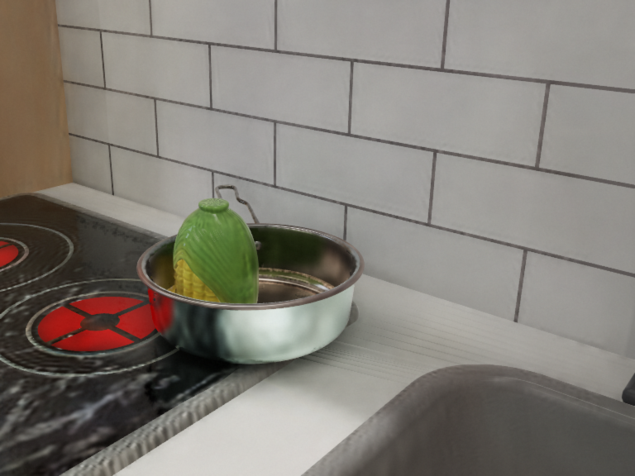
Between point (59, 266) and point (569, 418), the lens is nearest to point (569, 418).
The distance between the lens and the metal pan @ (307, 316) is 10.9 inches.
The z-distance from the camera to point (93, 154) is 19.7 inches.
